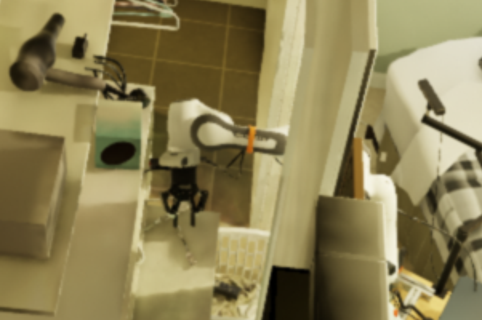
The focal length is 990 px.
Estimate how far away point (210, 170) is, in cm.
414.1
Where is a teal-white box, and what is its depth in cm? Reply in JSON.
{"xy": [114, 122], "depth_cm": 239.7}
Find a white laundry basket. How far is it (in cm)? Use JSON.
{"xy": [266, 234], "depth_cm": 365.4}
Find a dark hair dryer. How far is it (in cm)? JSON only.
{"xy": [26, 74], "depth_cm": 234.4}
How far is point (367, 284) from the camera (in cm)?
173.2
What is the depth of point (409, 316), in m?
3.407
